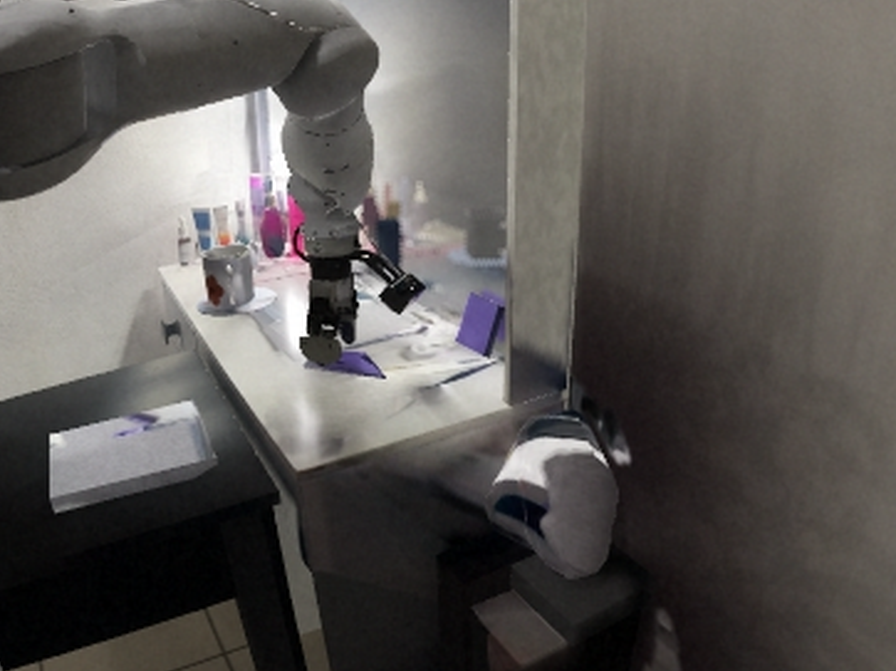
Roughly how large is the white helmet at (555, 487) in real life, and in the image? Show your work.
Physical size ≈ 15.3 cm
Edges: (505, 461), (613, 517)
Size in the image = √((613 − 505)² + (517 − 461)²) = 122 px
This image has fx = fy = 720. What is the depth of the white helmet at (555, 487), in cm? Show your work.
Distance = focal length × physical size / size in the image = 720 × 15.3 / 122 = 90.3 cm
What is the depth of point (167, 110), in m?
0.463
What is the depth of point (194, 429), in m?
0.843
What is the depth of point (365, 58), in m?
0.567
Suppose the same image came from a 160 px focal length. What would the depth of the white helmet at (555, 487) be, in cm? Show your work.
Distance = focal length × physical size / size in the image = 160 × 15.3 / 122 = 20.1 cm
